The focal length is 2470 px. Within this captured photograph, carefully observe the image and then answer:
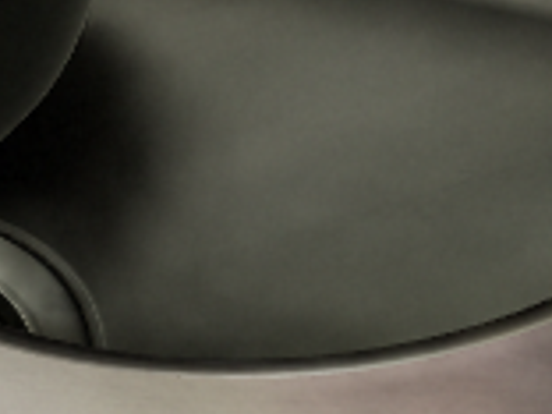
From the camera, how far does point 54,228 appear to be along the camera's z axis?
0.60 metres

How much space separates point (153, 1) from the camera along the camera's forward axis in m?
0.67

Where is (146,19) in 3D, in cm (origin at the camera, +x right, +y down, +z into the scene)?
(-3.5, -5.1, 66.7)

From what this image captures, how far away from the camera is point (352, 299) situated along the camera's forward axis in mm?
582

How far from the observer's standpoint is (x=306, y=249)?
1.955ft

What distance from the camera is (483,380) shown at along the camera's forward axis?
1.129ft

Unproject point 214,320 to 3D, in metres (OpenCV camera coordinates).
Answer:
(-0.014, 0.026, 0.578)

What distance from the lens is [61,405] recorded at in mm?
342

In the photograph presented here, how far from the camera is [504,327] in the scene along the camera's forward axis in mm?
352

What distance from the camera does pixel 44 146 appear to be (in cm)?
62.8

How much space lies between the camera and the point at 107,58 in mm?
655

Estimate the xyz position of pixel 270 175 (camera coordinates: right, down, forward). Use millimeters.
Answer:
(-1, -8, 617)
